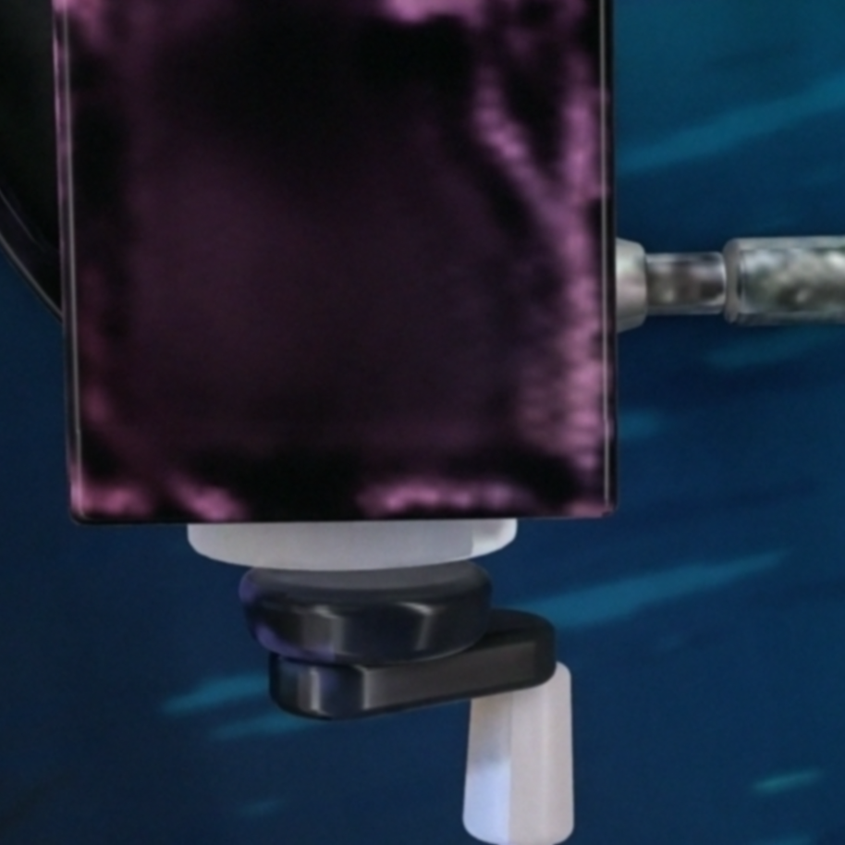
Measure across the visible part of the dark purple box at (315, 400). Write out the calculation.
Actual span ≈ 4.3 cm
Endpoints: (65, 403), (617, 398)
Apparent span = √((617 − 65)² + (403 − 398)²) = 552 px
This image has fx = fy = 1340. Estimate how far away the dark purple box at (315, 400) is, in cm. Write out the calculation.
Distance = focal length × actual span / apparent span = 1340 × 4.3 / 552 = 10.4 cm
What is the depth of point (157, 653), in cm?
19.3
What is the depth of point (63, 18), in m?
0.104
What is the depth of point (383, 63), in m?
0.104
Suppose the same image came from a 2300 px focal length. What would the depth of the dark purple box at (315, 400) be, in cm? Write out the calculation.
Distance = focal length × actual span / apparent span = 2300 × 4.3 / 552 = 17.9 cm
